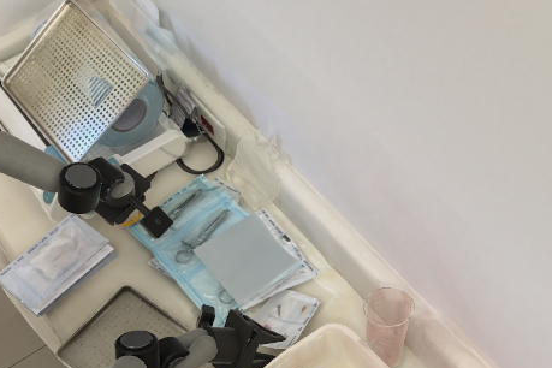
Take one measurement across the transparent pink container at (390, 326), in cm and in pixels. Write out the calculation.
Actual size ≈ 6.5 cm
Edge pixels: (365, 320), (406, 331)
Apparent size = √((406 - 365)² + (331 - 320)²) = 42 px
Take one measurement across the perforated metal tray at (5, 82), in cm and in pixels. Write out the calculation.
Actual size ≈ 22.2 cm
Edge pixels: (35, 124), (110, 36)
Apparent size = √((110 - 35)² + (124 - 36)²) = 116 px
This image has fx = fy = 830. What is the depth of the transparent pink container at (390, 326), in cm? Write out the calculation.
Depth = focal length · actual size / apparent size = 830 · 6.5 / 42 = 128.5 cm
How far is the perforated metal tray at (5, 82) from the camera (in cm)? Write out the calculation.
Depth = focal length · actual size / apparent size = 830 · 22.2 / 116 = 158.8 cm
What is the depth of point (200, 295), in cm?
146.8
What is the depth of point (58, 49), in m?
1.628
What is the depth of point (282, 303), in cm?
146.4
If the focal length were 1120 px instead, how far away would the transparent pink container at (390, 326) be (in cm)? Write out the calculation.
Depth = focal length · actual size / apparent size = 1120 · 6.5 / 42 = 173.3 cm
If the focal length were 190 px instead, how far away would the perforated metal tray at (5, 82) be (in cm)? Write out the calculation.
Depth = focal length · actual size / apparent size = 190 · 22.2 / 116 = 36.4 cm
